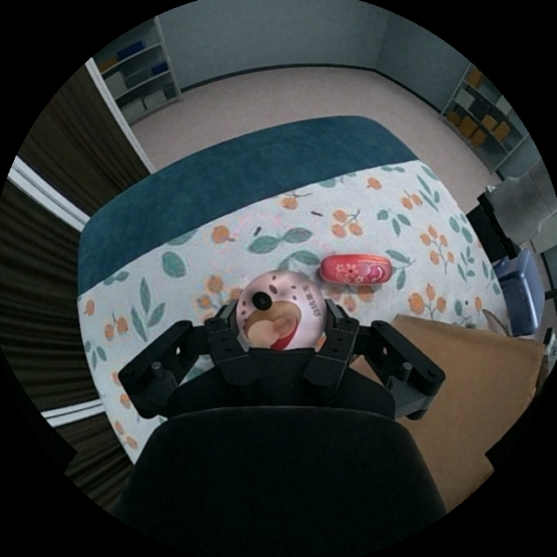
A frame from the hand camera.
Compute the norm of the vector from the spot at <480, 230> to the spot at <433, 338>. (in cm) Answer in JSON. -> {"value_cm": 41.8}
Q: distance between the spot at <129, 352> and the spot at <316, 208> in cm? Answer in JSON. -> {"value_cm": 30.8}
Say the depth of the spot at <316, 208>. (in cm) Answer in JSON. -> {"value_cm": 24.6}
